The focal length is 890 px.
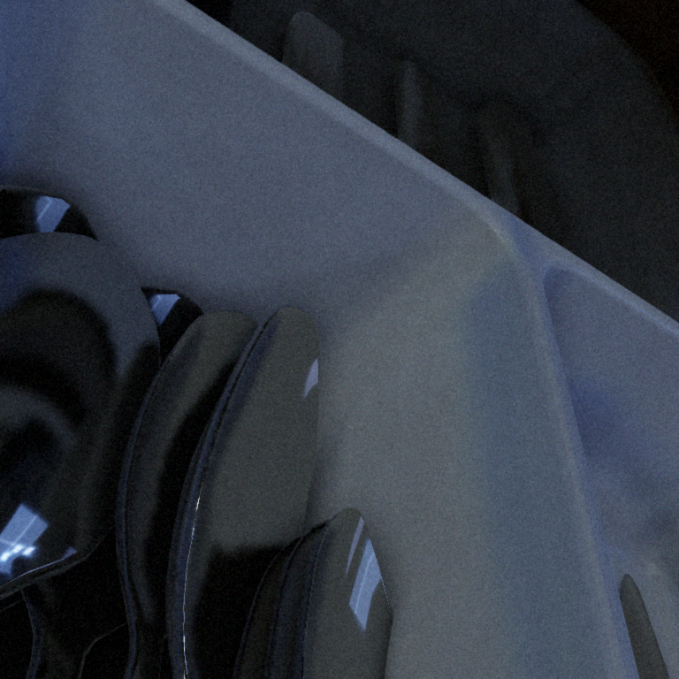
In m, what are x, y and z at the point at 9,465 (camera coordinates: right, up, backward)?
(-0.035, -0.014, -0.095)

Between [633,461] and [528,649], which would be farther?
[633,461]

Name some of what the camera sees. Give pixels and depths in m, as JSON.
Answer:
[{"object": "utensil", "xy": [343, 611], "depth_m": 0.118}]

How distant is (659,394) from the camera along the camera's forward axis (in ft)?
0.579

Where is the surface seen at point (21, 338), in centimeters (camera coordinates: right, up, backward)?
(-3.8, 0.0, -10.5)

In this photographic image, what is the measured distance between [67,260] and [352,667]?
6.6 centimetres

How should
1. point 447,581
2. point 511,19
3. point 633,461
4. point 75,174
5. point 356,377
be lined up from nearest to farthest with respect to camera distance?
point 447,581, point 75,174, point 356,377, point 633,461, point 511,19

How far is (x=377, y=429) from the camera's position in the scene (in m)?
0.149

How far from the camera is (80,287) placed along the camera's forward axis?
4.56 inches

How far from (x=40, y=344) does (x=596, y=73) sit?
0.895 ft

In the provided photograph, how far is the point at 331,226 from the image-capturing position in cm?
14.8

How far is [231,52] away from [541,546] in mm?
82

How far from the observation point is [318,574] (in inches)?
4.43

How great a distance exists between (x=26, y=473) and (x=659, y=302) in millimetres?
195

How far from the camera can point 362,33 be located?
30.9 cm

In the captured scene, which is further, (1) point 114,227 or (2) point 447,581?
(1) point 114,227

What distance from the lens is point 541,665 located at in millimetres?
100

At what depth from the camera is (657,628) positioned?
7.54 inches
